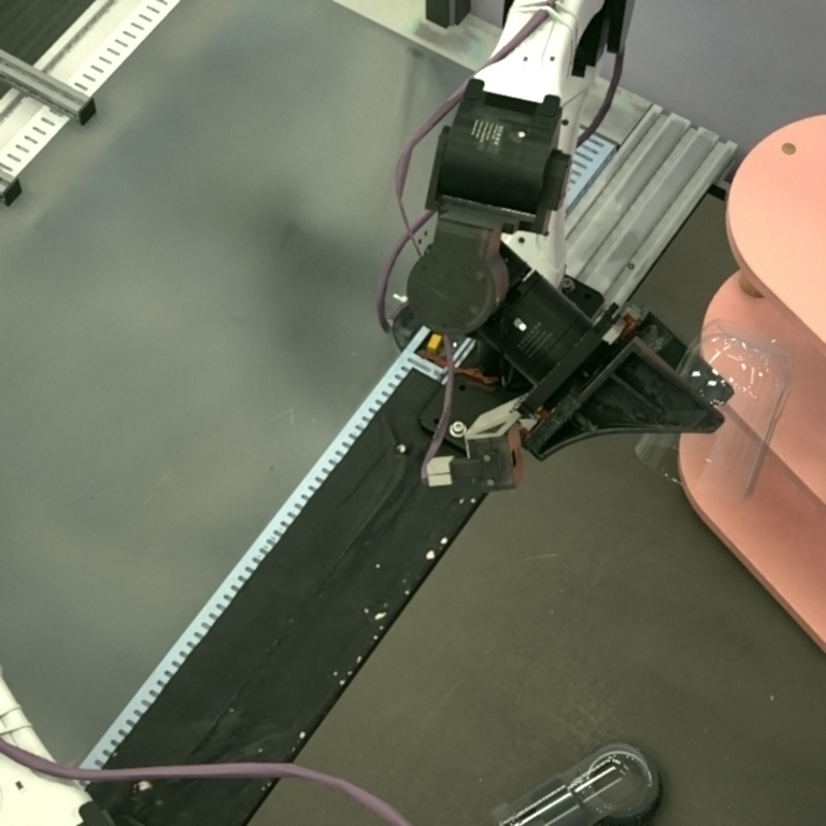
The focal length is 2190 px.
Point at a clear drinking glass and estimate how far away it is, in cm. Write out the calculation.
Location: (752, 360)
Edge pixels: (685, 488), (762, 332)
Span in pixels = sqrt((762 - 685)**2 + (488 - 332)**2) = 174 px
True span ~ 12.0 cm
Depth = focal length * true span / span in pixels = 2190 * 12.0 / 174 = 151.0 cm
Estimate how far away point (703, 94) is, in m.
1.987
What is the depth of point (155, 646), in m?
1.748
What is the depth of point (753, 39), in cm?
189.1
